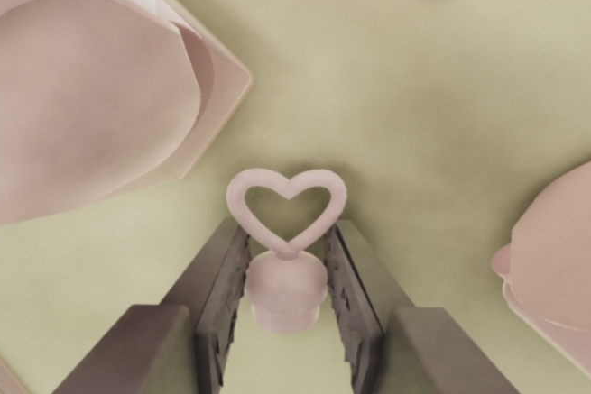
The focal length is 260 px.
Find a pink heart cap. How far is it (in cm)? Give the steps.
Pixel: (280, 295)
Edge pixels: (284, 333), (286, 178)
Size in the image = sqrt((286 - 284)**2 + (333 - 178)**2) = 155 px
Real size ~ 3.8 cm
Distance = focal length * real size / size in the image = 260 * 3.8 / 155 = 6.4 cm
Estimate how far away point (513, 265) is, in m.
0.060
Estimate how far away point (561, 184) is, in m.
0.064
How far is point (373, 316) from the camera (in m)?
0.039
